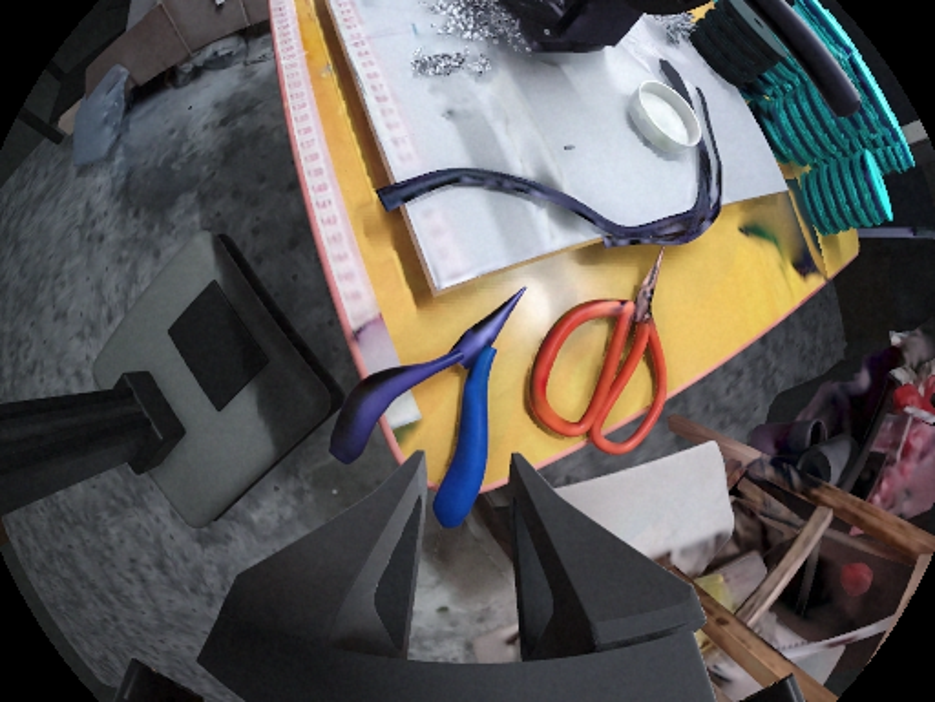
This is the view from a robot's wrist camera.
<question>Am I to the right of the grey white board at column 550, row 105, meaning I should slide left? Reply YES or NO.</question>
<answer>NO.</answer>
<question>Find the distance between the pliers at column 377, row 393 and the camera. (in metres)</question>
<answer>0.147 metres.</answer>
<question>How far forward of the tool tip is the long dark strap, along the tool axis? (in metres)</question>
<answer>0.072 metres.</answer>
<question>alignment move for the red scissors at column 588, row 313? (in metres)</question>
<answer>Right by 0.059 metres / up by 0.029 metres.</answer>
<question>how much further does the gripper need to advance to be level with the red scissors
(in metres)</question>
<answer>0.074 metres.</answer>
